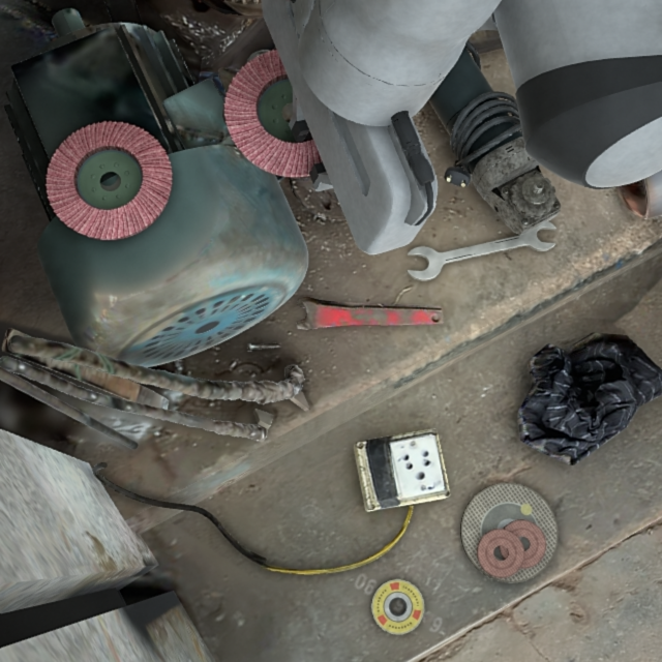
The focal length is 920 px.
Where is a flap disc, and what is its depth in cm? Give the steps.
Pixel: (80, 207)
Endpoints: (51, 157), (166, 203)
Apparent size = √((166 − 51)² + (203 − 157)²) = 124 px
Real size ≈ 10.3 cm
Depth = focal length × real size / apparent size = 920 × 10.3 / 124 = 76.4 cm
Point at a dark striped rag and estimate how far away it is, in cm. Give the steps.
Pixel: (561, 395)
Endpoints: (524, 443), (632, 341)
Apparent size = √((632 − 524)² + (443 − 341)²) = 149 px
Real size ≈ 16.1 cm
Depth = focal length × real size / apparent size = 920 × 16.1 / 149 = 99.4 cm
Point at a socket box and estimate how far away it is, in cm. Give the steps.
Pixel: (403, 479)
Endpoints: (359, 477), (443, 462)
Apparent size = √((443 − 359)² + (477 − 462)²) = 85 px
Real size ≈ 9.0 cm
Depth = focal length × real size / apparent size = 920 × 9.0 / 85 = 97.4 cm
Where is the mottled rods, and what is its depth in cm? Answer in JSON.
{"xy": [149, 401], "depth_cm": 92.1}
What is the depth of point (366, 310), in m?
0.985
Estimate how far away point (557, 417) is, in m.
0.963
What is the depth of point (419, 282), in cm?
99.8
